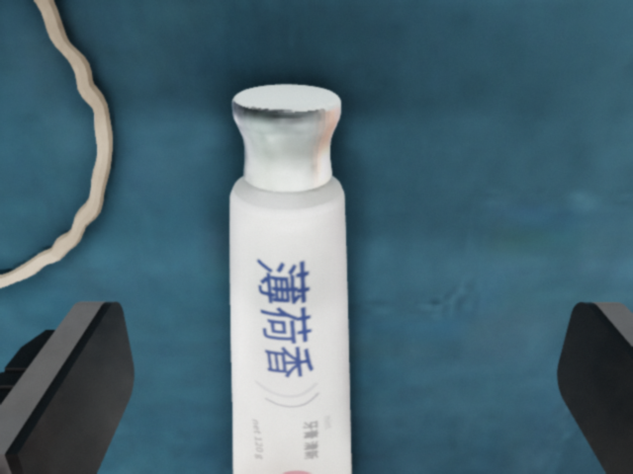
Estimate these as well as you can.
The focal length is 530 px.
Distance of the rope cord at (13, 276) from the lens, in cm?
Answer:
18.5 cm
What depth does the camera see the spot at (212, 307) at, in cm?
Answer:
19.6 cm
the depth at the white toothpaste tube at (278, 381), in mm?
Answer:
178 mm
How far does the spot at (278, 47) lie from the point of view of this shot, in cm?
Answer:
15.6 cm
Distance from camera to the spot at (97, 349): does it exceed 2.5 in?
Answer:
Yes
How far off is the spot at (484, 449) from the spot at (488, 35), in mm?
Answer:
170 mm
